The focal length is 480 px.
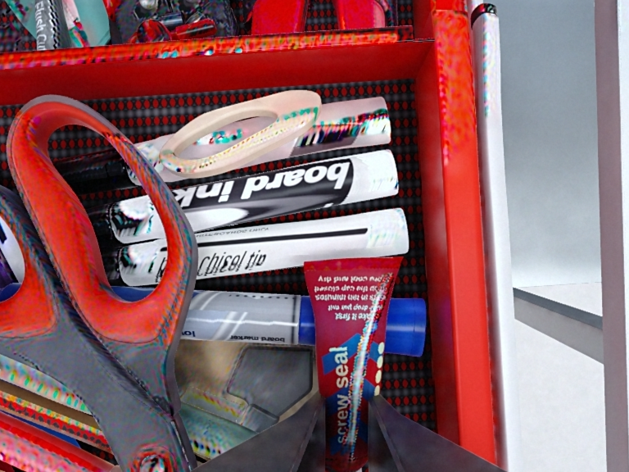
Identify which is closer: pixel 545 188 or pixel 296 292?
pixel 296 292

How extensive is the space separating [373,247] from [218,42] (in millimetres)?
73

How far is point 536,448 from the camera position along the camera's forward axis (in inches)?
42.91

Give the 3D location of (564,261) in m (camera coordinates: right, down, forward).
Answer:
(0.462, 0.048, 0.867)

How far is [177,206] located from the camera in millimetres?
140

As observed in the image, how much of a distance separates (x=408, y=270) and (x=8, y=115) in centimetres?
14.5

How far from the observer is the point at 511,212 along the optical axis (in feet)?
2.860

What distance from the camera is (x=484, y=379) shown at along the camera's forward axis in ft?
0.433

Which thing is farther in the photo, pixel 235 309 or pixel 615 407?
pixel 615 407

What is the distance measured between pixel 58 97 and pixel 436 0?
0.422ft

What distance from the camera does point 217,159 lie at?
0.464 ft

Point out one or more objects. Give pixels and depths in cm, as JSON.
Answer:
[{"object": "black white marker", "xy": [235, 196], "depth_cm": 15.0}]

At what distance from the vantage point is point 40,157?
0.139m

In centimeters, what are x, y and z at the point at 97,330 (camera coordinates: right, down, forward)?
(-5.7, 2.5, 13.3)

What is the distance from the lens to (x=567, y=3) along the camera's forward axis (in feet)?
2.826

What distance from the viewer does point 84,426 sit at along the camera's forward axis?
154 mm

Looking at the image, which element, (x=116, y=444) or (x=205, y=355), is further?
(x=205, y=355)

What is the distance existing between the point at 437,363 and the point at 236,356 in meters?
0.066
